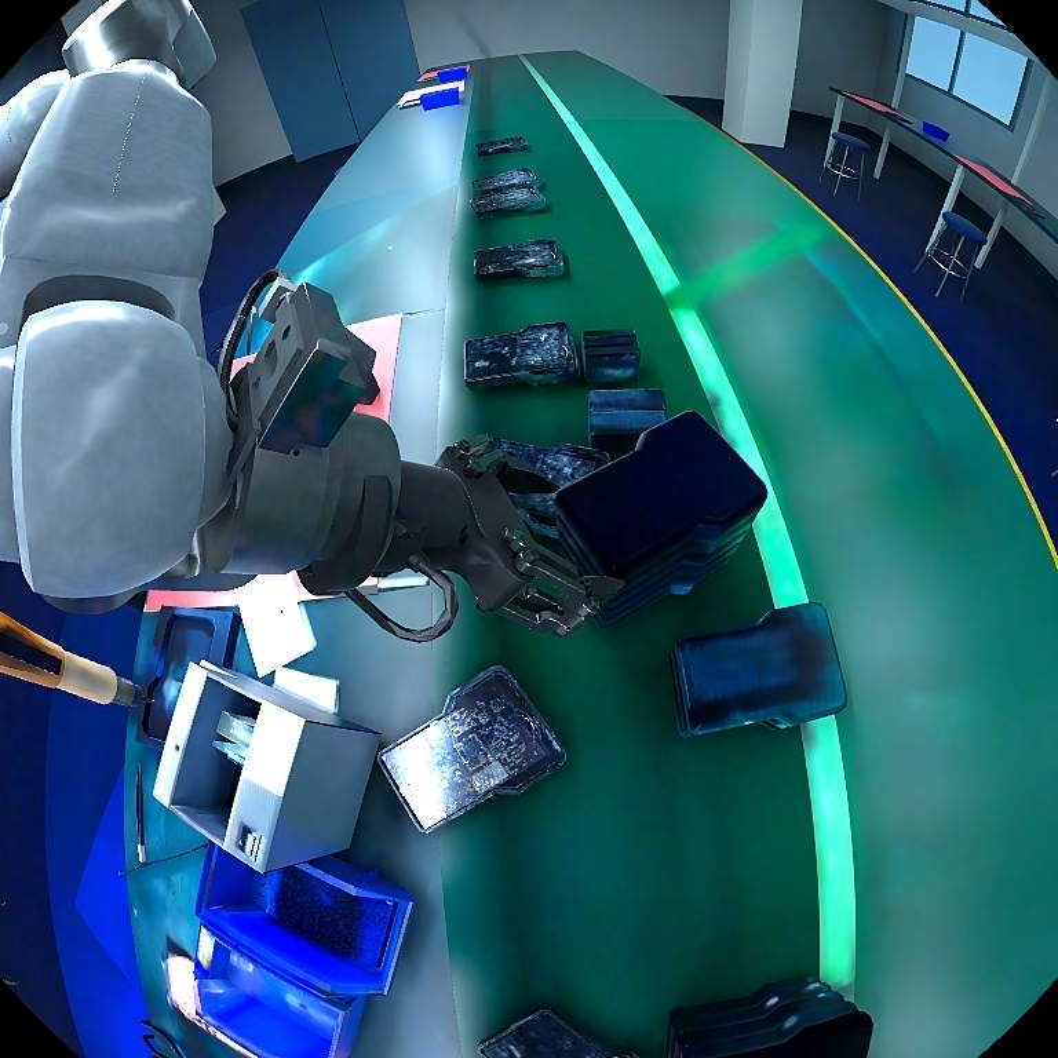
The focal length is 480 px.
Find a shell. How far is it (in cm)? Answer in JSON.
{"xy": [642, 520], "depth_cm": 32.2}
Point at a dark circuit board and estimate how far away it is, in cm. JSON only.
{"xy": [528, 356], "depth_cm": 58.6}
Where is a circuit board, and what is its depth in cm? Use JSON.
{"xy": [455, 772], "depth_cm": 36.7}
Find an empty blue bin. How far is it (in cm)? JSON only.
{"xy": [215, 963], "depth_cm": 27.1}
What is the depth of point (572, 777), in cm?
37.4
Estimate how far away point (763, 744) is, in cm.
36.5
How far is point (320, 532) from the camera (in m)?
0.150
